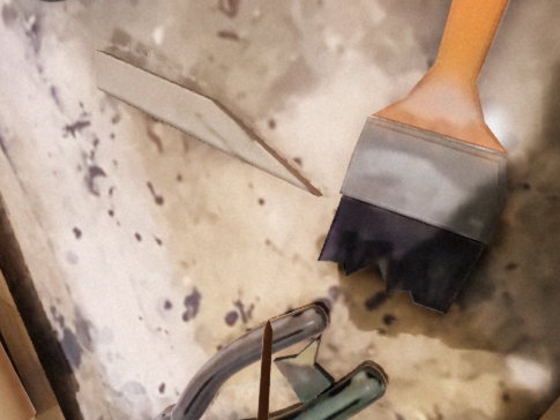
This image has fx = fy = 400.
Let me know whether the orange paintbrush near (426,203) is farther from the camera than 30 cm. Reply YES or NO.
NO

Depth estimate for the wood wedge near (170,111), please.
around 20.4 cm

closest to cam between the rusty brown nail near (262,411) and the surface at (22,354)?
the rusty brown nail near (262,411)

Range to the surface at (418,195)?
around 14.7 cm

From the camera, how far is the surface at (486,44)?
around 13.2 cm

